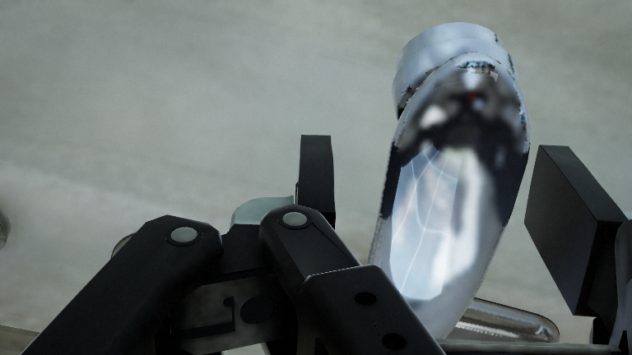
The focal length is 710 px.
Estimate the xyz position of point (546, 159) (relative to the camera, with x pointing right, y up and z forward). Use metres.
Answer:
(0.051, 0.004, 0.159)

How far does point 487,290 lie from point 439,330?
0.711ft

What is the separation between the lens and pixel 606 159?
1.604ft

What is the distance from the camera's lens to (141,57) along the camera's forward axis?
1.326 feet

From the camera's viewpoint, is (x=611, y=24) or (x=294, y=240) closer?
(x=294, y=240)

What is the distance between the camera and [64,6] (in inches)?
16.15

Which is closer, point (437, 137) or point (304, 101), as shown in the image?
point (437, 137)

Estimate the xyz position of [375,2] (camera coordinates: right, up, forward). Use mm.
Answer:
(40, 118, 481)

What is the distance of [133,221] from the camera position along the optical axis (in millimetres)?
356

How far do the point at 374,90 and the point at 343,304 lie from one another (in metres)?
0.37

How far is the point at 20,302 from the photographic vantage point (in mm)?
391

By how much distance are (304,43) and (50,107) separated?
6.74 inches

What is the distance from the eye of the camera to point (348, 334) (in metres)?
0.09

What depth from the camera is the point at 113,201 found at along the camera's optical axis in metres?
0.35

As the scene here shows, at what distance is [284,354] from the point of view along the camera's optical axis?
0.12 m

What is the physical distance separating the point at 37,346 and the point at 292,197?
2.39 inches

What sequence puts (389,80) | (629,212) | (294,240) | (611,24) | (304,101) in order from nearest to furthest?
(294,240) < (629,212) < (304,101) < (389,80) < (611,24)
